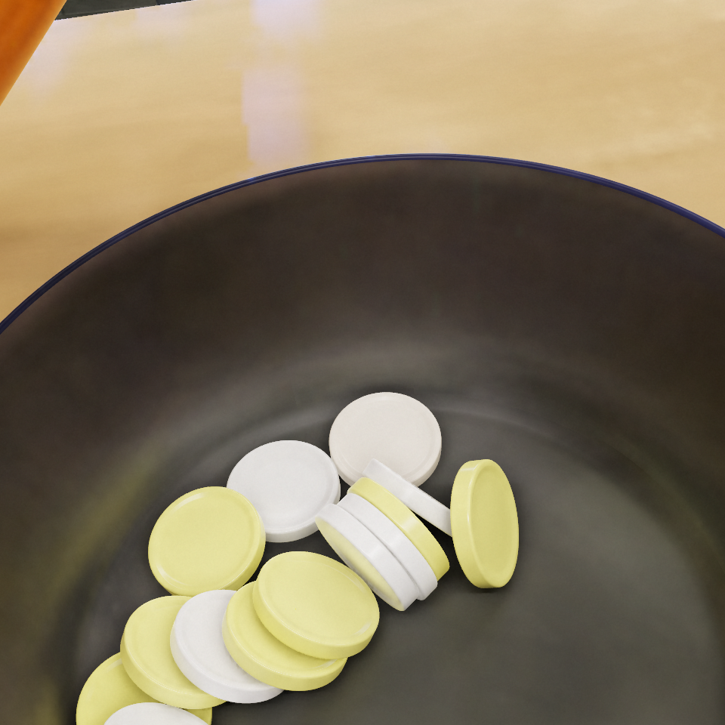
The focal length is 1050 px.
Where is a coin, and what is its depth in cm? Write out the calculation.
Position in the image: (365, 566)
Edge pixels: (321, 510), (412, 602)
Span in the image = √((412 − 321)² + (602 − 510)²) = 129 px
Physical span ≈ 2.6 cm
Depth = focal length × physical span / span in the image = 1050 × 2.6 / 129 = 21.2 cm
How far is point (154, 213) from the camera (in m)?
0.331
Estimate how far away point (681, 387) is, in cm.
22.0
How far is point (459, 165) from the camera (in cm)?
22.5
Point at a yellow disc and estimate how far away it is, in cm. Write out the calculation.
Position in the image: (495, 532)
Edge pixels: (479, 459), (489, 588)
Span in the image = √((489 − 479)² + (588 − 459)²) = 129 px
Physical span ≈ 2.6 cm
Depth = focal length × physical span / span in the image = 1050 × 2.6 / 129 = 21.2 cm
